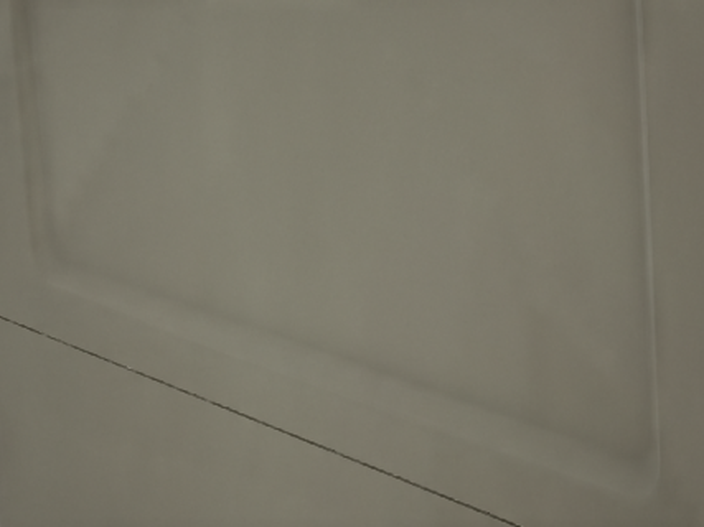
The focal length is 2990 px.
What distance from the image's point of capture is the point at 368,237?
0.50 metres

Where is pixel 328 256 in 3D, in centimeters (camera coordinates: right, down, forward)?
(-0.4, -0.1, 51.1)

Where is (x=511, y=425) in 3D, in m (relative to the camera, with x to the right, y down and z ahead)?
(0.025, 0.025, 0.467)

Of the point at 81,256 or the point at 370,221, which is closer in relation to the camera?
the point at 370,221

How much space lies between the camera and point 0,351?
2.096 ft

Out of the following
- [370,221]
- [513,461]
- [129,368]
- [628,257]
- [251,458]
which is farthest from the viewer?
[129,368]

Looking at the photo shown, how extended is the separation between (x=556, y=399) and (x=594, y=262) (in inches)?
1.02

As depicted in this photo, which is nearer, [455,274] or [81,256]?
[455,274]

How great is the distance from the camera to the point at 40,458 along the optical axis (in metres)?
0.63

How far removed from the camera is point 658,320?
42.4 cm

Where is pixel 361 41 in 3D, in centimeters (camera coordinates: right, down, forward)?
(0.2, -3.6, 49.0)

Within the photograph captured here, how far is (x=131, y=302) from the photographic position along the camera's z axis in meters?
0.58

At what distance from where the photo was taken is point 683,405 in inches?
16.61

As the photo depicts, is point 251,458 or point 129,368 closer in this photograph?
point 251,458

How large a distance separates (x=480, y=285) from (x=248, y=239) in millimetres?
78

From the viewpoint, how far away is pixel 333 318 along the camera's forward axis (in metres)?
0.51

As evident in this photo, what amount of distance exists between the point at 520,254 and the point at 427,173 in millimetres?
28

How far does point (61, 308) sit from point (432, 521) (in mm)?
143

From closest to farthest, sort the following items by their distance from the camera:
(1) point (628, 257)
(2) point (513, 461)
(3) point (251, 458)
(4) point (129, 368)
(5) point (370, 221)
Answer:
(1) point (628, 257)
(2) point (513, 461)
(5) point (370, 221)
(3) point (251, 458)
(4) point (129, 368)

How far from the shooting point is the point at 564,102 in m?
0.44

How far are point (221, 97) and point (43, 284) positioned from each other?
0.306 ft

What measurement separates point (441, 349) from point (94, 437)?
0.453 ft

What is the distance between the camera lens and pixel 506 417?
0.47m
